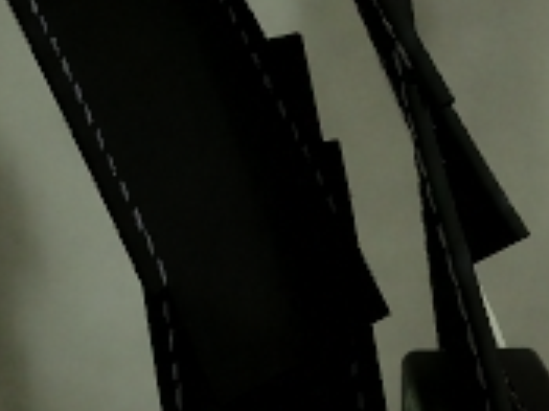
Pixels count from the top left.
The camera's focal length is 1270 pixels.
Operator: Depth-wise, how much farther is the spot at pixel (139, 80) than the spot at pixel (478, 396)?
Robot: Relative to the spot at pixel (478, 396), the spot at pixel (139, 80) is further back by 2.7 centimeters.
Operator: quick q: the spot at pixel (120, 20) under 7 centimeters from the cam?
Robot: no
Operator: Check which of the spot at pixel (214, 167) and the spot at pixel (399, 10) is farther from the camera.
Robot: Between the spot at pixel (214, 167) and the spot at pixel (399, 10), the more distant from the lens is the spot at pixel (214, 167).
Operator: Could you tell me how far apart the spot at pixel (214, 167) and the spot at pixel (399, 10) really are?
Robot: The distance separating the spot at pixel (214, 167) and the spot at pixel (399, 10) is roughly 3.9 centimeters.
